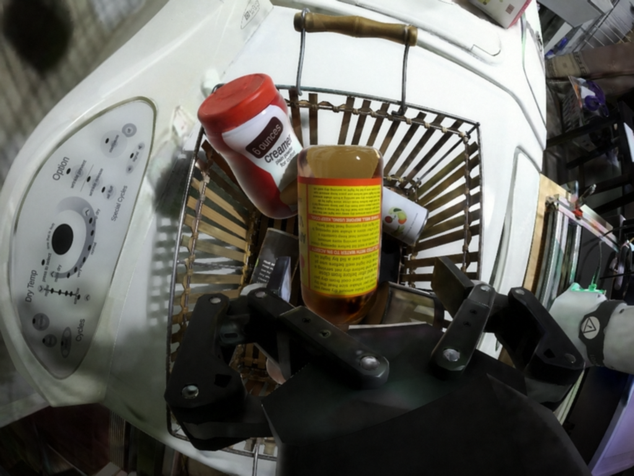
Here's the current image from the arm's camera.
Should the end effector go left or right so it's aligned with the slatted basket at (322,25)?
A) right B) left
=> B
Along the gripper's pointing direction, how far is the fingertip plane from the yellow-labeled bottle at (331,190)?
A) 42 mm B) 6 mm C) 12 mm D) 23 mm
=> A
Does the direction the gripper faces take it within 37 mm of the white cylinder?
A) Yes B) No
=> B
